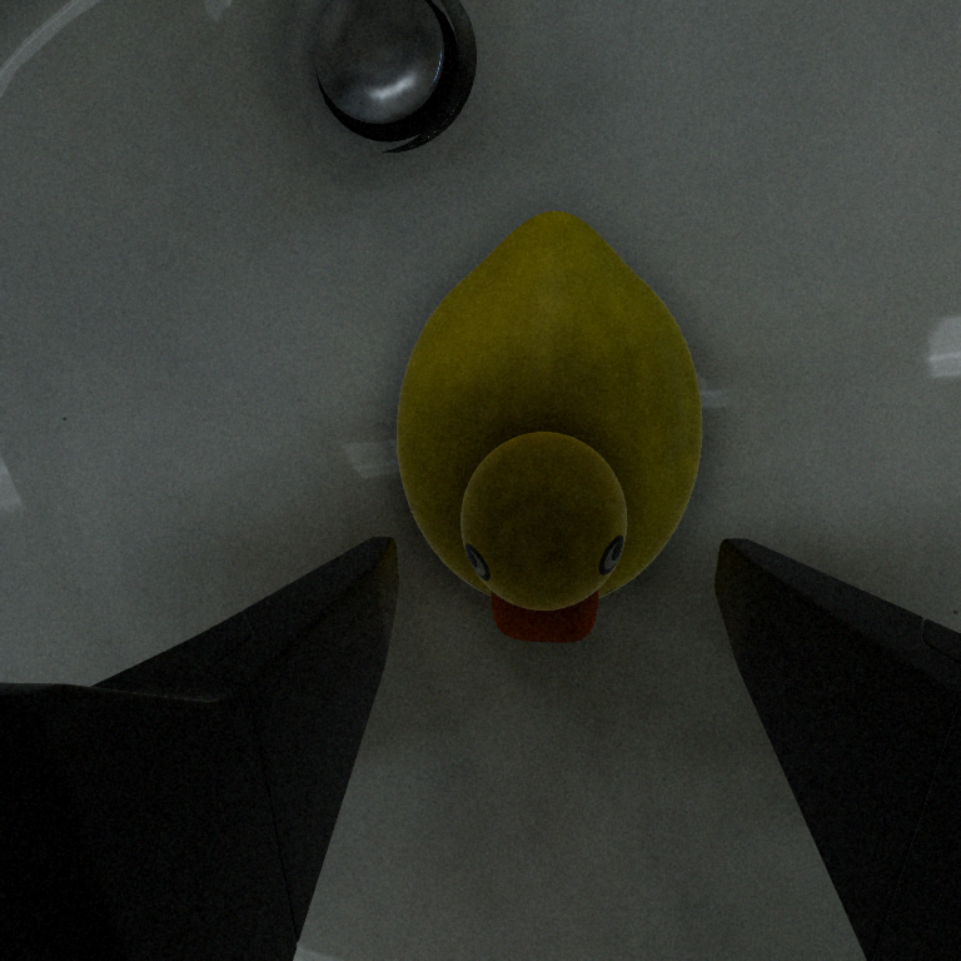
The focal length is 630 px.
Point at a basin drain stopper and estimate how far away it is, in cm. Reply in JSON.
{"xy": [368, 68], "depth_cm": 16.6}
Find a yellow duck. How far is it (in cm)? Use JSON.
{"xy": [527, 491], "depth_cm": 10.9}
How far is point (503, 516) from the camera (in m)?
0.110
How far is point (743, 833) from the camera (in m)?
0.166
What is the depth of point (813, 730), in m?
0.079
